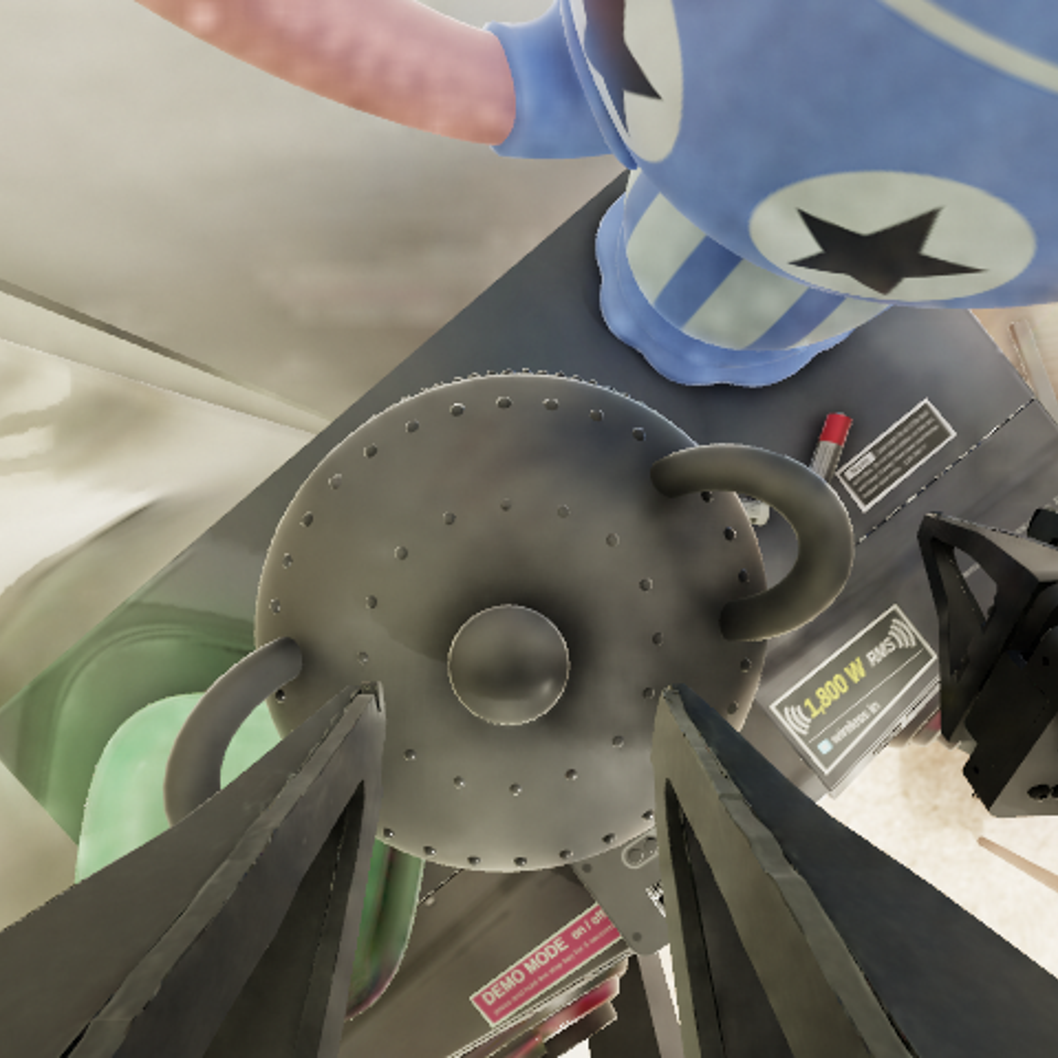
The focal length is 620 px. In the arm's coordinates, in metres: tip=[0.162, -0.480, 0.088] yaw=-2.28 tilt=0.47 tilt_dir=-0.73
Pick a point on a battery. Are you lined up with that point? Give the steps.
Battery: pixel (834, 437)
Spot straight below the gripper: (519, 695)
Gap right in the picture ≈ 0.132 m
Gap up in the picture ≈ 0.063 m
Picture right, in the arm's axes = (cos(yaw), sin(yaw)) = (cos(-2.28), sin(-2.28)) = (-0.651, -0.759)
Picture up, in the arm's axes = (-sin(yaw), cos(yaw)) = (0.759, -0.651)
Move = gap right * picture right + gap up * picture up = 0.132 * (-0.651, -0.759) + 0.063 * (0.759, -0.651) = (-0.038, -0.141) m
New position = tip + move = (0.162, -0.480) + (-0.038, -0.141) = (0.124, -0.621) m
Distance to move = sqrt((-0.038)^2 + (-0.141)^2) = 0.146 m
Lined up (within 0.02 m)? 0.146 >= 0.02, so no
